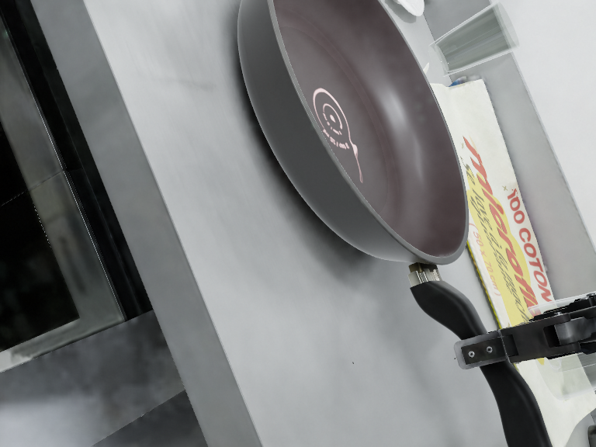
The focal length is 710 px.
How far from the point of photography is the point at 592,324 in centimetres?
46.7

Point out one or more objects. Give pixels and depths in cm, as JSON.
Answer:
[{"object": "frying pan", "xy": [409, 201], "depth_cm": 69.9}, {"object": "clear drinking glass", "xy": [464, 45], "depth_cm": 101.6}]

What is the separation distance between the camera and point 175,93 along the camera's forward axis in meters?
0.46

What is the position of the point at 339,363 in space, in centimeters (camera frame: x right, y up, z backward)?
(3.0, -10.2, -51.2)

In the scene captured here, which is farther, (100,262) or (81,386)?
(81,386)

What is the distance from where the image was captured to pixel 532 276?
41.42 inches

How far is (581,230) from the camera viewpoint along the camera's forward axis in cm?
105.2

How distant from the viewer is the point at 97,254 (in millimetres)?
506

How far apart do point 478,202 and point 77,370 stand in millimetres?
558

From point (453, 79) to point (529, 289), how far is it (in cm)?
34.4

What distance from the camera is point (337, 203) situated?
503mm

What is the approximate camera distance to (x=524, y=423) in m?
0.52

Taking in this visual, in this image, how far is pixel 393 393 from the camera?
56.5cm

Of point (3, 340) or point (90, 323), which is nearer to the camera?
point (90, 323)

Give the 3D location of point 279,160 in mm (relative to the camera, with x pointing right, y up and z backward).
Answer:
(-13, 46, -517)

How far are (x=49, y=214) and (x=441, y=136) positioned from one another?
40.2cm

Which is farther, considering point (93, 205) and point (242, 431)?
point (93, 205)

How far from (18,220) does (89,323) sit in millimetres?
97
